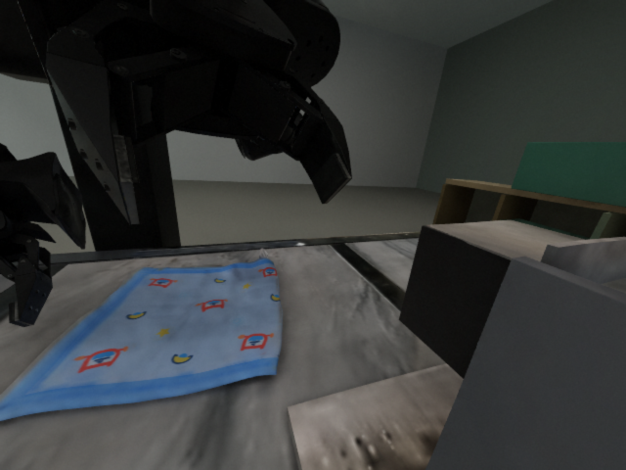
[INFO] the light blue towel located at (224, 314) camera distance: 328 millimeters
[INFO] the point at (184, 391) depth estimate: 225 millimeters
[INFO] additional distance the point at (64, 176) beyond the point at (599, 384): 237 millimeters
[INFO] the point at (457, 415) depth beyond the point at (540, 343): 27 millimeters
[INFO] d(the point at (156, 363), the light blue towel located at (224, 314)): 94 millimeters
[INFO] point-to-point distance the point at (184, 391)–the point at (64, 176): 310 millimeters
